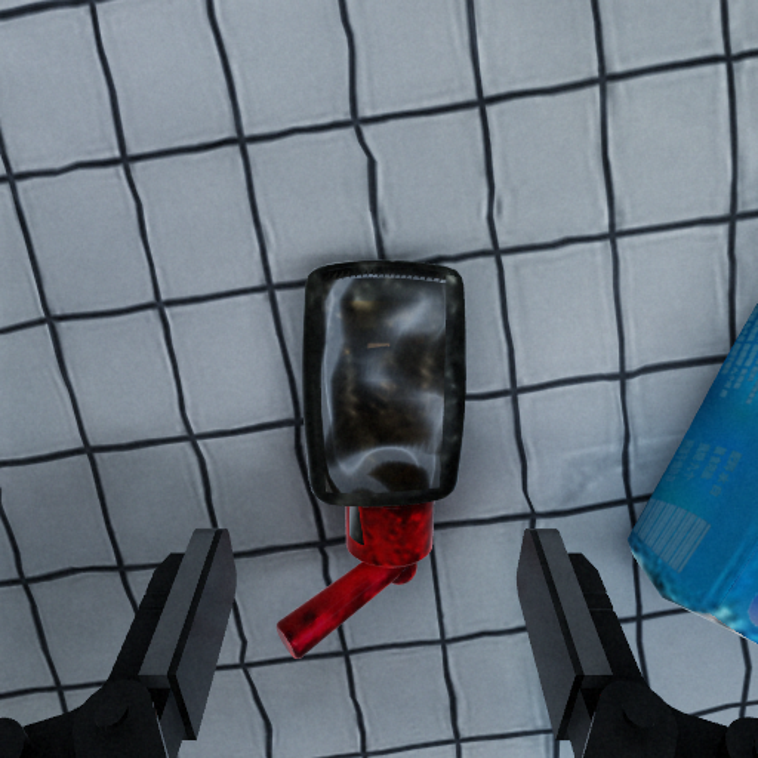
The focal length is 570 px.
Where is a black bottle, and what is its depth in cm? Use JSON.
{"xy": [372, 378], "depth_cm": 16.5}
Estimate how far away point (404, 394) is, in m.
0.166
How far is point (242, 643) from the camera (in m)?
0.220
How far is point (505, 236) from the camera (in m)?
0.186
